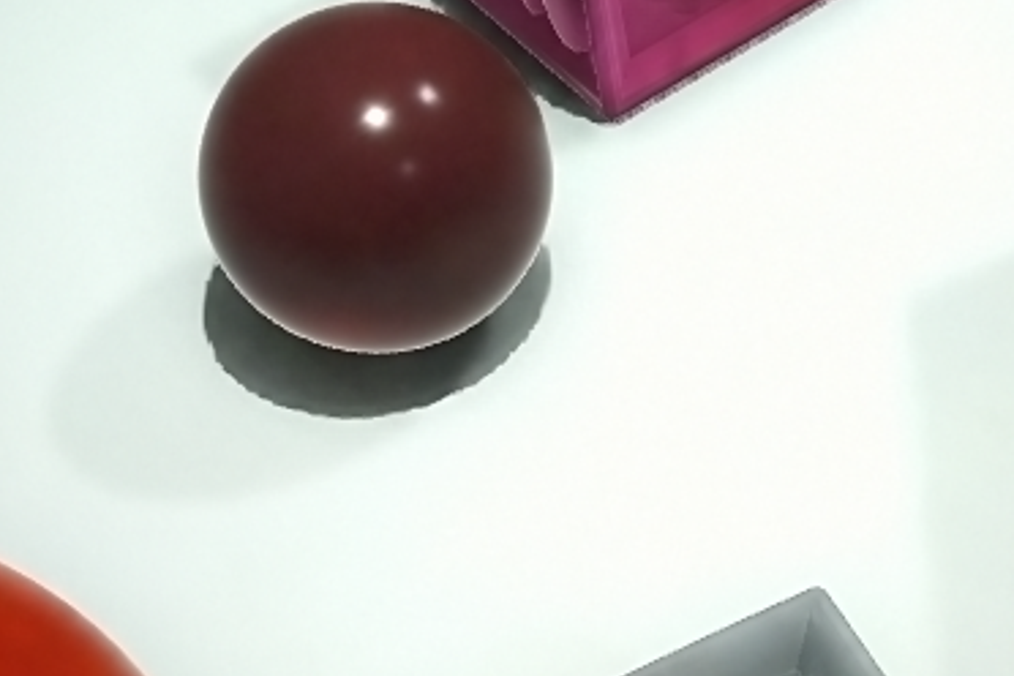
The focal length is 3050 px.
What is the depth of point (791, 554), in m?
0.429
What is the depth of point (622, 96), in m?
0.497
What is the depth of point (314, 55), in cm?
44.0
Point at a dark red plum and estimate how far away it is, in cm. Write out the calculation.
Position in the image: (391, 227)
Edges: (217, 98), (534, 256)
Apparent span = √((534 − 217)² + (256 − 98)²) = 354 px
True span ≈ 5.2 cm
Distance = focal length × true span / apparent span = 3050 × 5.2 / 354 = 44.8 cm
